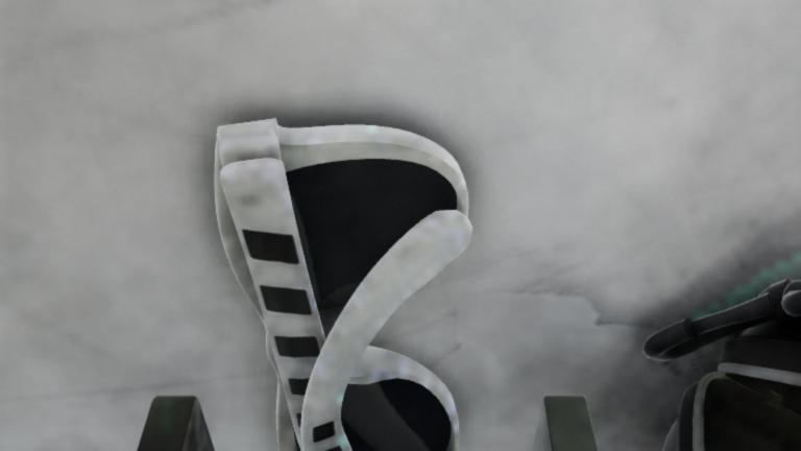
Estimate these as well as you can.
How distant is the white sunglasses at pixel [352, 264] from the gripper fingertips? Roughly is fine. -> The distance separating the white sunglasses at pixel [352, 264] from the fingertips is 0.03m.
Could you work out how far sideways the hand needs to shift to line up with the spot at [616, 337]? Roughly is fine. -> The side offset from the fingertips to the spot at [616, 337] works out to 0.06m to the right.
Tell me if the spot at [591, 21] is further right than the fingers. Reply YES or NO. -> YES
Determine whether the gripper is lined up with the spot at [550, 245] to a tolerance of 0.02m. Reply YES or NO. -> NO
In the direction the gripper is pointing, how far off is the spot at [616, 337]? Roughly is fine. -> The approach-axis offset between the TCP and the spot at [616, 337] is 0.03m.
How far forward is the spot at [591, 21], measured from the fingertips along where the gripper points? Roughly is fine. -> For the fingertips to be even with the spot at [591, 21], the arm must advance 0.03m.
would 0.063m of forward travel leave the gripper short of the spot at [550, 245]
Reply YES or NO. -> NO
